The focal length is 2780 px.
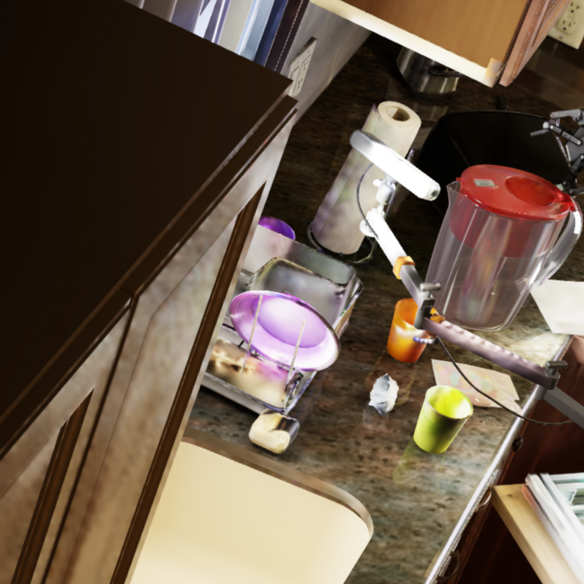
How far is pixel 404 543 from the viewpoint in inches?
167.33

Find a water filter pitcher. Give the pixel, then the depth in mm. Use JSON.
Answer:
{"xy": [467, 248], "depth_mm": 4647}

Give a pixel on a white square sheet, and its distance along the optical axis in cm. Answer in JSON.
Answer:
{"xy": [553, 299], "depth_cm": 490.8}

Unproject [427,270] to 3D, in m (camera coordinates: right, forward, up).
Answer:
(0.237, 4.869, 0.038)

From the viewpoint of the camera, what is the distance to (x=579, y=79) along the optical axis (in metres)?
5.42

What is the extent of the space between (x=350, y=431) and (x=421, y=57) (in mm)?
1108

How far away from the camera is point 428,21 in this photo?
14.453 ft

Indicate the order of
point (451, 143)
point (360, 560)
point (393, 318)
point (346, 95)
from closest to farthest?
point (360, 560) < point (393, 318) < point (451, 143) < point (346, 95)

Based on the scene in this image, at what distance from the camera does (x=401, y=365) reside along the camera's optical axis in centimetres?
461.9

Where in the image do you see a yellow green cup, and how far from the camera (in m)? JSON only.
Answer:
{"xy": [438, 436], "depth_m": 4.424}

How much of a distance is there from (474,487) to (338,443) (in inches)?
8.97

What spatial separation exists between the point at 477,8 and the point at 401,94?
3.171 feet

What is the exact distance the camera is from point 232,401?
4.41 meters

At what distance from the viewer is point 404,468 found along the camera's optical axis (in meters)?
4.40

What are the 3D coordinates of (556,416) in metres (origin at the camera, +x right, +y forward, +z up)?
(0.480, 5.053, -0.226)

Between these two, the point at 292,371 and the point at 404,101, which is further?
the point at 404,101

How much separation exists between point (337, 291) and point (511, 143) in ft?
1.96

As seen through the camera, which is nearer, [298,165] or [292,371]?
[292,371]

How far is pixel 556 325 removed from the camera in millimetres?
4845

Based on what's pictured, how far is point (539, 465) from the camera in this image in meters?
5.12
